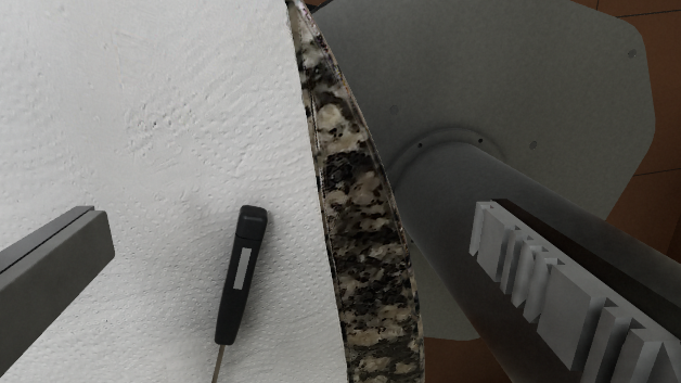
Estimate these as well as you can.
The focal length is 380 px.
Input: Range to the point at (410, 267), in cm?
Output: 15.6 cm
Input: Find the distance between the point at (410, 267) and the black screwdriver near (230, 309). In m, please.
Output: 0.073 m
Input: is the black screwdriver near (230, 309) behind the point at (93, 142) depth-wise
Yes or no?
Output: yes
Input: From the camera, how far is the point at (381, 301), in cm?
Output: 16.0 cm
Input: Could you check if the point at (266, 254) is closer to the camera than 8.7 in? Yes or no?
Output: yes
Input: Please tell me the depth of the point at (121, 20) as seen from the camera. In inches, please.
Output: 3.9 in
